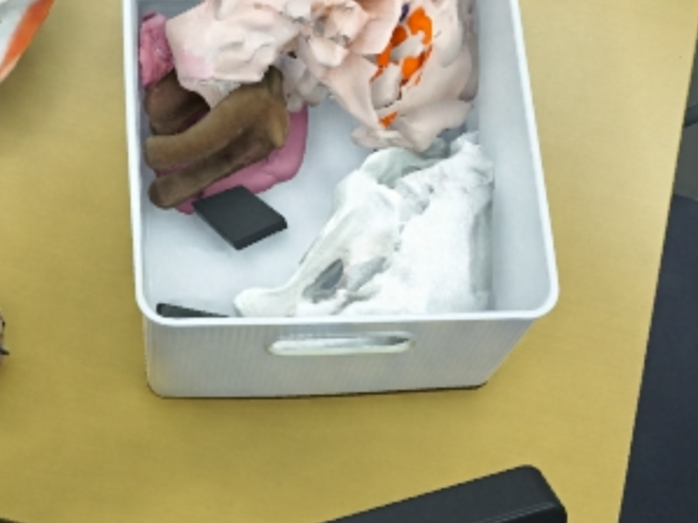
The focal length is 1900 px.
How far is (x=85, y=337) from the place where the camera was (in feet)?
4.66

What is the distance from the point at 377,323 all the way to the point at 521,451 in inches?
7.72

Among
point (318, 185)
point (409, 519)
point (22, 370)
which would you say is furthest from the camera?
point (318, 185)

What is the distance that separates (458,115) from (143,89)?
0.830ft

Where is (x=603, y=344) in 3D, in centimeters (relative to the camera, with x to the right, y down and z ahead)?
(19.4, 6.3, 146.9)

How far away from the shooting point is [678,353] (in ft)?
5.68

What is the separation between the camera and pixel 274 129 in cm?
143.2

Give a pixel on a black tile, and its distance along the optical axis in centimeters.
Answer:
(255, 225), 145.2 centimeters

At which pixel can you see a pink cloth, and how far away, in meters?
(271, 173), 1.478 meters

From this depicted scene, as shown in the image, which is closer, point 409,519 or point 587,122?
point 409,519

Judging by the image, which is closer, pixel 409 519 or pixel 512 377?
pixel 409 519

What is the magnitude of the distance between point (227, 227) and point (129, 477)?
0.21 metres

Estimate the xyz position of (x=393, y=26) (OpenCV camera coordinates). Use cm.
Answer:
(3.3, -17.5, 142.3)

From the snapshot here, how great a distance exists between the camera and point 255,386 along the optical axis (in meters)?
1.39

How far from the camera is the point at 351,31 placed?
1.42 meters

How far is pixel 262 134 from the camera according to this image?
56.82 inches

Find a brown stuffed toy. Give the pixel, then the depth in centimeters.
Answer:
(253, 108), 143.5 centimeters

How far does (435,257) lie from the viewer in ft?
4.55

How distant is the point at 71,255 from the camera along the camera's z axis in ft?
4.75

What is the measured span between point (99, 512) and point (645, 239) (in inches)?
18.98
